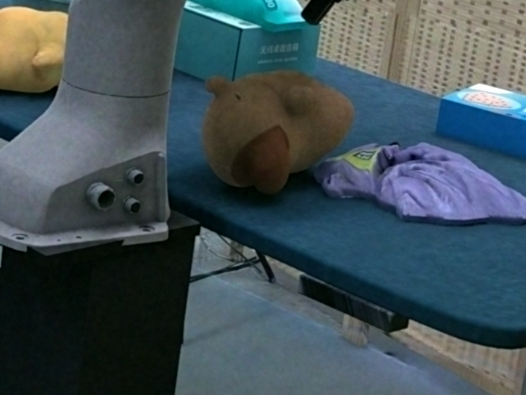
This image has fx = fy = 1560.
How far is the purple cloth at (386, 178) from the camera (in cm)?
184.4
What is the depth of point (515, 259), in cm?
170.9
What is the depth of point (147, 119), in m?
1.565
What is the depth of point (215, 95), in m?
1.769
